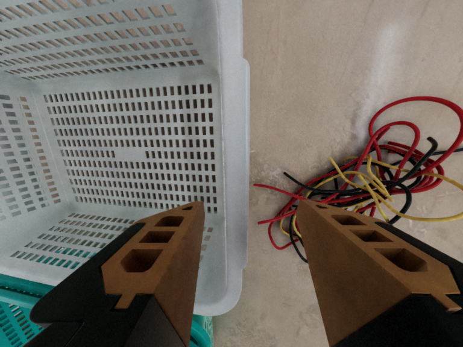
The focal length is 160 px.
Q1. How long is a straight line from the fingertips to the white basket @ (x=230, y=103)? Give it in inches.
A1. 2.5 inches

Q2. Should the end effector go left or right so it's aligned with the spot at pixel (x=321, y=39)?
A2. Right

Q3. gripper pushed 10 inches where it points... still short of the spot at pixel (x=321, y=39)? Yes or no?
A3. No

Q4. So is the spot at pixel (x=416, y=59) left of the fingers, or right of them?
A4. Right

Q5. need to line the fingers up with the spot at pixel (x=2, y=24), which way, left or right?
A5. Left

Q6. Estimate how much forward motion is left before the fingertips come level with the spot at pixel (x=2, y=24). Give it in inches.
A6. 3.9 inches

